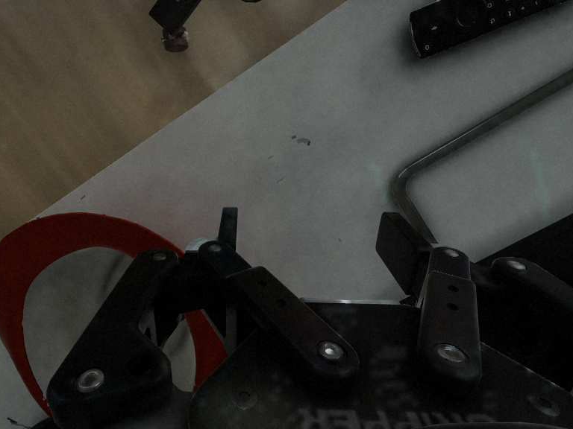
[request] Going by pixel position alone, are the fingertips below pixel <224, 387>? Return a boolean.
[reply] False
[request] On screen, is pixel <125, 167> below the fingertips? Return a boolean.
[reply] False
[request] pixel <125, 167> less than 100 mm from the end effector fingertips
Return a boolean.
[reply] False
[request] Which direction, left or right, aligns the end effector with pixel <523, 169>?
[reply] Right
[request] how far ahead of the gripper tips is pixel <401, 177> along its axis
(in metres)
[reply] 0.149 m
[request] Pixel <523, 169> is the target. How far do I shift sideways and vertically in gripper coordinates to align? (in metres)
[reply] 0.229 m to the right, then 0.019 m down
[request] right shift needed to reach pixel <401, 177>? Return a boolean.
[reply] True
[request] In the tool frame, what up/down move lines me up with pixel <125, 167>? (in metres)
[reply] 0.025 m down
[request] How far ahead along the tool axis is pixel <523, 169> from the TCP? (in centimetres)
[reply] 15.5 cm
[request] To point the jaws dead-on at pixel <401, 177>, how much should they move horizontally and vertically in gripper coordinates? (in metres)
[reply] 0.114 m to the right, then 0.026 m down
